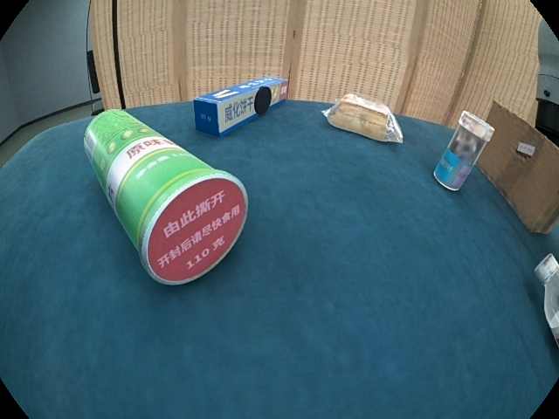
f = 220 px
Between the bread at (355, 118) and the small cylindrical container at (470, 150), the object deeper in the scene is the bread.
Between the bread at (355, 118) and the small cylindrical container at (470, 150), the distance is 180 mm.
Of point (197, 243) and the blue cookie box at (245, 100), the one farther from the camera is the blue cookie box at (245, 100).
Between point (207, 187) and point (179, 132), the nearer to the camera turns out to be point (207, 187).
Seen from the camera, point (524, 161) lies at a depth of 216 mm.
The estimated depth of point (176, 57) from the camera is 769 mm.
